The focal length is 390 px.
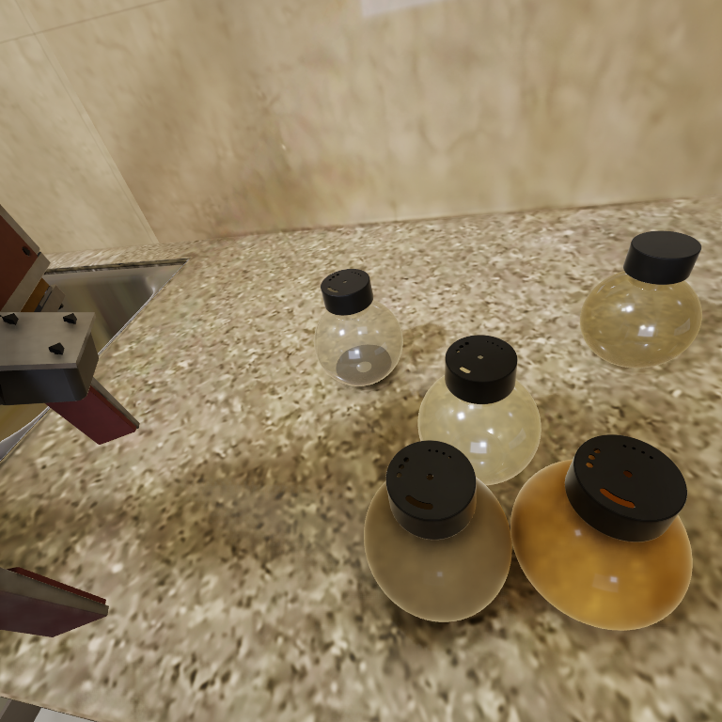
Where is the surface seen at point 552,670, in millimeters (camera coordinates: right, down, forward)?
(98, 158, 199)

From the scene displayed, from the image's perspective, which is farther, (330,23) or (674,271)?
(330,23)

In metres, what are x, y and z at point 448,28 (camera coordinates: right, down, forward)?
(0.100, -0.379, 0.444)

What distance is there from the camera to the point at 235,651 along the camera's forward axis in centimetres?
22.9

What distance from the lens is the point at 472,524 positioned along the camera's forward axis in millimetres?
189

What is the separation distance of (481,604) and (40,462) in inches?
15.78

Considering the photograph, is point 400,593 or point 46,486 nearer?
point 400,593

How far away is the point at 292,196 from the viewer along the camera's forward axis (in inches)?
24.07

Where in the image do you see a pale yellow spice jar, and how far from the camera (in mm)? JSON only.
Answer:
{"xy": [654, 337], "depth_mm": 286}

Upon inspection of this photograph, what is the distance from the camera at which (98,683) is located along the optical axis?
0.749ft

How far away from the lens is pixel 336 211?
2.026 ft

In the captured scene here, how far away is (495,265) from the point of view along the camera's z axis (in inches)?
18.81

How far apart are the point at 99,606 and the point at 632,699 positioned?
9.55 inches

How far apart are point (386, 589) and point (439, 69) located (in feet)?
1.800

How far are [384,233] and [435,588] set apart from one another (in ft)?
1.664

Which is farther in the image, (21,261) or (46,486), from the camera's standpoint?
(46,486)

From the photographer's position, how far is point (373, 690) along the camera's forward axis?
8.08 inches

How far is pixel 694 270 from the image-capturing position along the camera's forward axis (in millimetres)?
409
